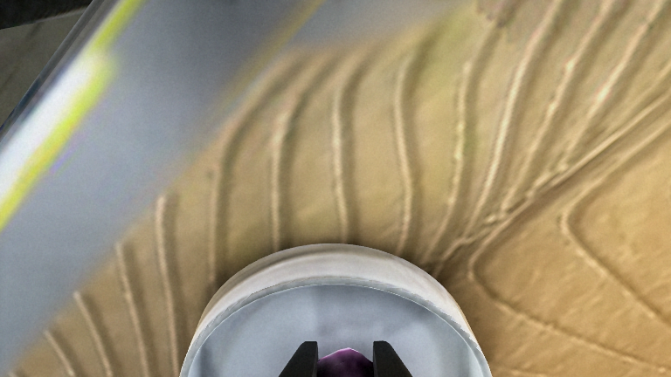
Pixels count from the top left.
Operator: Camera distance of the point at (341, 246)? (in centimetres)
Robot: 11.1 cm
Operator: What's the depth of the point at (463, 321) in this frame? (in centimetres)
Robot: 10.9 cm
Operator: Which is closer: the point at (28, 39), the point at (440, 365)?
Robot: the point at (440, 365)
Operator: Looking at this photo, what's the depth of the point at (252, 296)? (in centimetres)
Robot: 10.2 cm
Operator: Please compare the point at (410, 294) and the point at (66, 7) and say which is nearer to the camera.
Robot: the point at (410, 294)
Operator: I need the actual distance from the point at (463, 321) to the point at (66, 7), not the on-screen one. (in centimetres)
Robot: 72.0 cm
